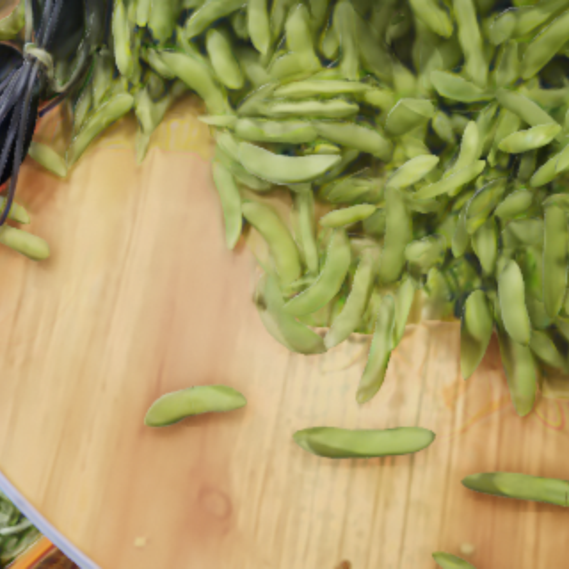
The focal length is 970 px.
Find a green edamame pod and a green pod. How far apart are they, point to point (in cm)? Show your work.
Green edamame pod: pixel (381, 447), depth ≈ 43.6 cm
Green pod: pixel (553, 244), depth ≈ 39.9 cm
Gap across the image ≈ 10.9 cm
Depth gap = 43.6 - 39.9 = 3.7 cm
Total distance = sqrt(gap across the image^2 + depth gap^2) = sqrt(10.9^2 + 3.7^2) = 11.5 cm
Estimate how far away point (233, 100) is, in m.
0.54
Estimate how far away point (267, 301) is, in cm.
48.5
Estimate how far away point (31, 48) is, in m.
0.56
